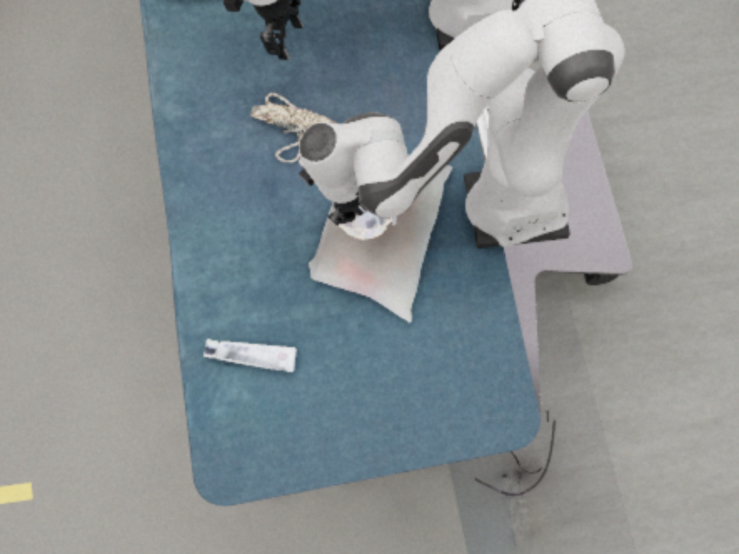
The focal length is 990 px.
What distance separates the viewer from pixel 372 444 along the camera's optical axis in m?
1.96

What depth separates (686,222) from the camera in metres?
2.97

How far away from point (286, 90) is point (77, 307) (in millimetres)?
995

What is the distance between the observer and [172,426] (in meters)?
2.71

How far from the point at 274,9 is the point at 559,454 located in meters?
1.46

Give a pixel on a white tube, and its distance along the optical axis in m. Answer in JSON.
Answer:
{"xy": [231, 354], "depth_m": 1.983}

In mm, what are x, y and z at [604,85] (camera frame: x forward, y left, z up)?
(1471, -354, 288)

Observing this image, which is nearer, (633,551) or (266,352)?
(266,352)

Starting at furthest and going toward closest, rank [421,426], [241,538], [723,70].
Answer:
[723,70] → [241,538] → [421,426]

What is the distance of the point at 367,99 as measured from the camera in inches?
87.90

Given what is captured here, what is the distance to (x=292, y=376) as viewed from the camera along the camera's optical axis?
78.81 inches

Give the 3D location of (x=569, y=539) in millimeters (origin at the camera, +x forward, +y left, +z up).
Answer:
(2626, -538, -707)

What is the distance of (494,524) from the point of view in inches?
103.73

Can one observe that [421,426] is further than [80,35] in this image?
No

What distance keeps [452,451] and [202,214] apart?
2.382 ft

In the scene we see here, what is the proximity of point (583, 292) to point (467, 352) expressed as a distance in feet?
3.13

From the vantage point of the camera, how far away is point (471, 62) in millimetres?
1485

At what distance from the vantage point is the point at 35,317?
2.80 m
